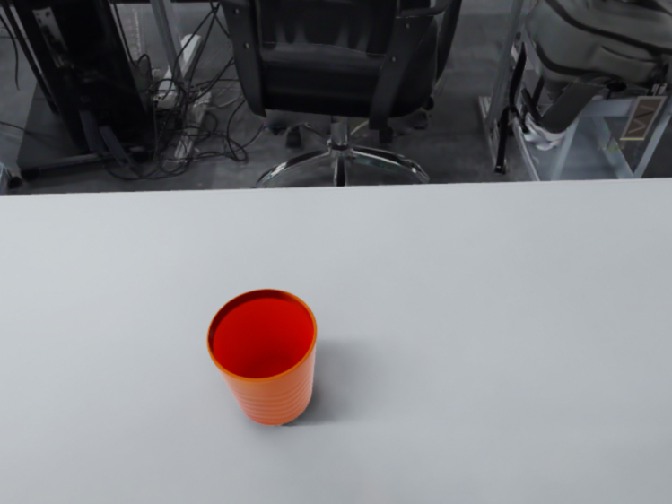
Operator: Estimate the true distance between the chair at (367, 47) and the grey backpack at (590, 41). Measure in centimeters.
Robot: 45.5
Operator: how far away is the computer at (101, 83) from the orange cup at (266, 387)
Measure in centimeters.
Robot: 143.9
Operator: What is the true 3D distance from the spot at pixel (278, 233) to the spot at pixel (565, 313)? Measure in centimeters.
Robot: 25.7
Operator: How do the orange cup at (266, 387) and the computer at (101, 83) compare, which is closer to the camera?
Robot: orange cup
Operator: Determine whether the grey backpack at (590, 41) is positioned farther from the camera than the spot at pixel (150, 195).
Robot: yes
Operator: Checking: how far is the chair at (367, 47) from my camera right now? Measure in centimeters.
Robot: 114.7
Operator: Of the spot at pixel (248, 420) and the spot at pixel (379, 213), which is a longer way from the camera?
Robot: spot at pixel (379, 213)
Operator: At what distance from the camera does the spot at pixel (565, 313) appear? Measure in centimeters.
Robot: 43.5
